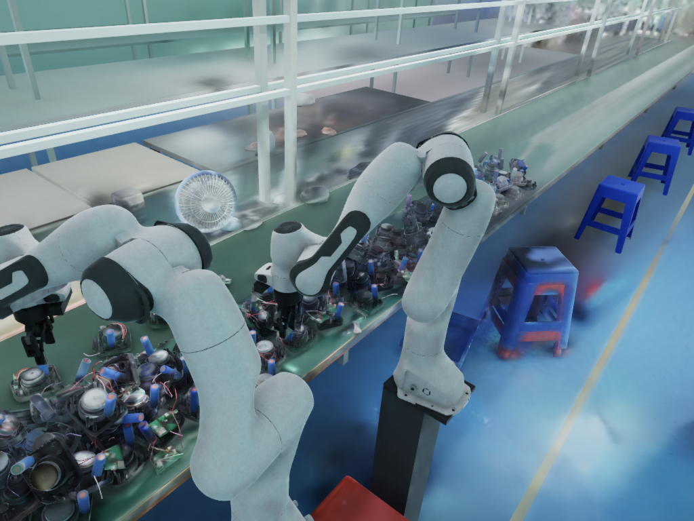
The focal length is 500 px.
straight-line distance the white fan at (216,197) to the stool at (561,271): 168 cm.
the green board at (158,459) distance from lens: 118 cm.
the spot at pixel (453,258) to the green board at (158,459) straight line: 83 cm.
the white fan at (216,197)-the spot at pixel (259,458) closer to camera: The spot at pixel (259,458).
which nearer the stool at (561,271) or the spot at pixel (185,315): The spot at pixel (185,315).
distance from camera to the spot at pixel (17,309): 99 cm.
